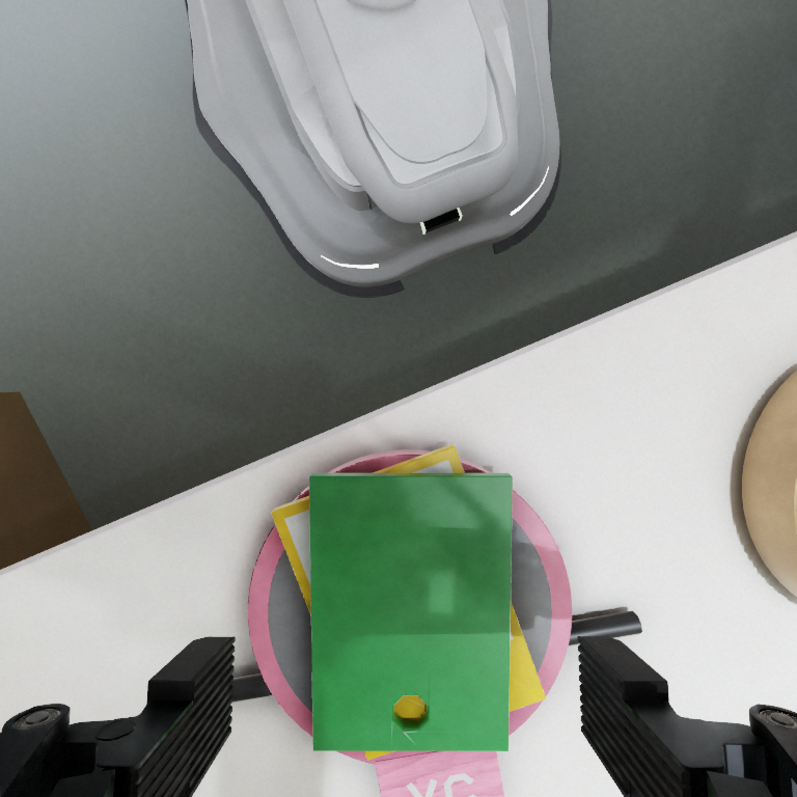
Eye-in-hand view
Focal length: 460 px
The three-part move needed to put the fingertips on the green card @ (384, 601) is 0.5 cm left, 0.6 cm up and 3.4 cm forward.
The three-part move needed to put the fingertips on the surface at (136, 705) is 8.4 cm left, 3.2 cm down and 5.8 cm forward.
The three-part move needed to put the fingertips on the surface at (486, 754) is 2.4 cm right, 4.2 cm down and 5.0 cm forward.
The lateral move that lines the hand up with the surface at (64, 623) is 10.5 cm left.
The depth at the surface at (64, 623) is 14.2 cm.
